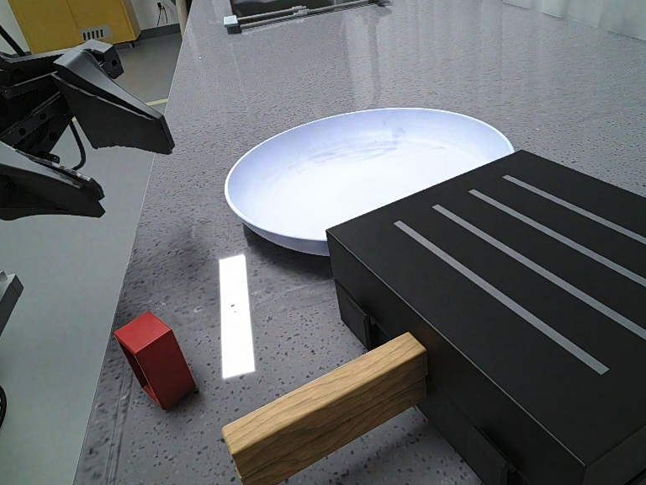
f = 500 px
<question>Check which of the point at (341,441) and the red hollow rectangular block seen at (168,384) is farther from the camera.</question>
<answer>The red hollow rectangular block seen at (168,384)</answer>
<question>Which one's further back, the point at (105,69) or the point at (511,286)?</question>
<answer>The point at (105,69)</answer>
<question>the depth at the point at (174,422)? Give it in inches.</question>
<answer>9.9in</answer>
